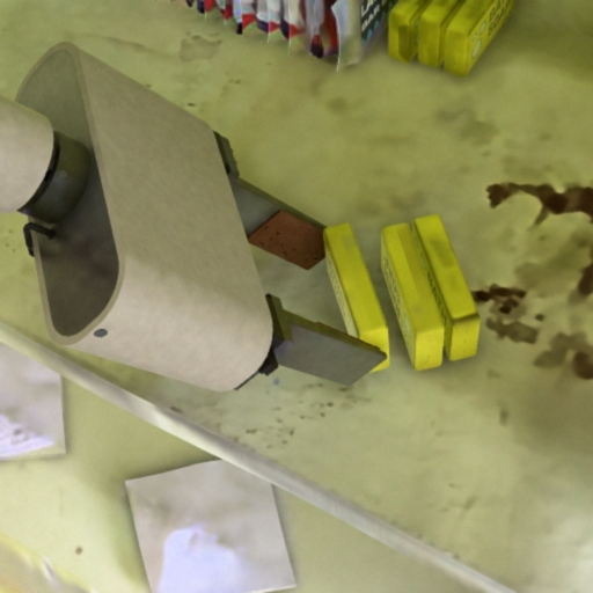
Input: How far is the soap pack at pixel <302, 21> from where the picture was taken?
A) 1296mm
B) 397mm
C) 219mm
D) 717mm
Output: D
Input: depth of the yellow soap box at pixel <357, 313>
A) 564mm
B) 1147mm
C) 2333mm
Output: A
Input: In the actual world, the soap pack at pixel <302, 21> is how far from the yellow soap box at pixel <357, 313>?
A) 416mm
B) 738mm
C) 235mm
D) 133mm
Output: C
Input: What's the distance from my viewpoint to the point at <136, 351>?
A) 709mm
B) 449mm
Output: B
Input: Is the point at <109, 317> nearer the camera than the point at <431, 255>, or is it the reverse?
A) the point at <109, 317>
B) the point at <431, 255>
Output: A
Input: At what distance from the camera does the point at <291, 260> appear?
A) 1162mm
B) 611mm
Output: B
Input: Estimate depth: the point at <193, 326>.
A) 1610mm
B) 854mm
C) 453mm
D) 241mm
Output: C
Input: What's the length of the vector from the point at <109, 317> to the point at <136, 351>?
A) 46mm
B) 84mm
C) 25mm
Output: C
